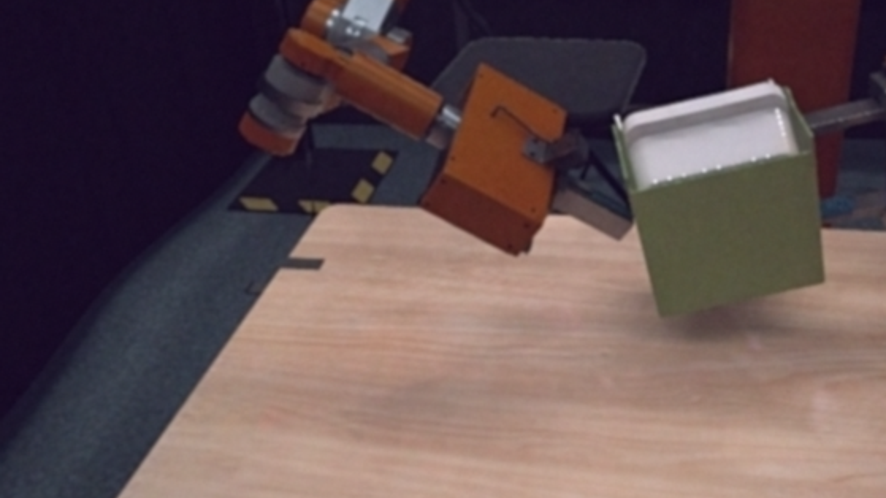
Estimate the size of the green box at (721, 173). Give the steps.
Actual size ≈ 17.0 cm
Opposite edges: (704, 98), (751, 297)
Size in pixels = √((751 − 704)² + (297 − 98)²) = 204 px
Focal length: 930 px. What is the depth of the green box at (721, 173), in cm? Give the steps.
Depth = focal length × actual size ÷ size in pixels = 930 × 17.0 ÷ 204 = 77.5 cm
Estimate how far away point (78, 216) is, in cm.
198.8
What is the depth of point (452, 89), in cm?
179.7
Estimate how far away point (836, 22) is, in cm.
107.9
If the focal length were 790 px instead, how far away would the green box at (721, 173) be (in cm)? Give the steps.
Depth = focal length × actual size ÷ size in pixels = 790 × 17.0 ÷ 204 = 65.8 cm
